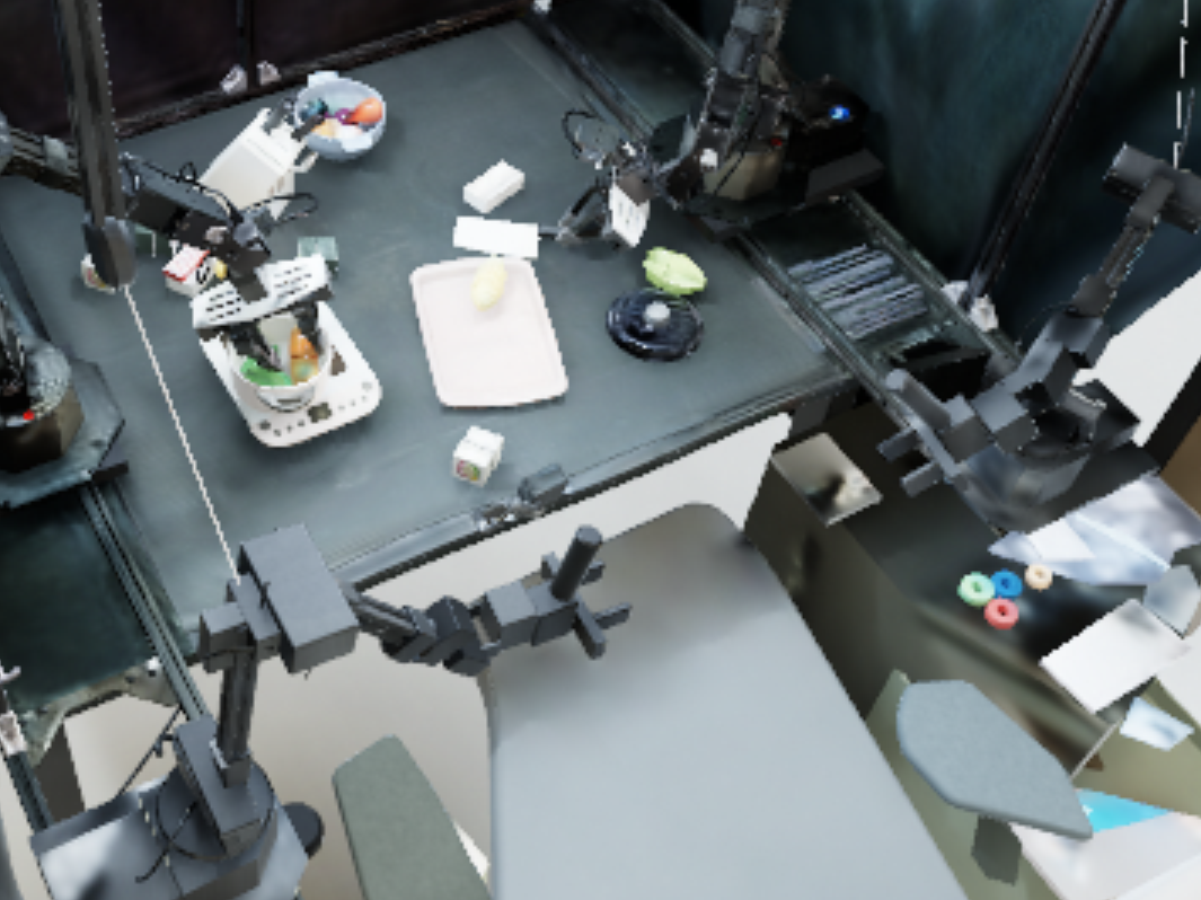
Q1. the black round toy pot lid, width
A1. 0.4 feet

Q2. Could you work out the distance between the black round toy pot lid at pixel <671, 326> and the cutting board at pixel <475, 353>?
A2. 0.8 feet

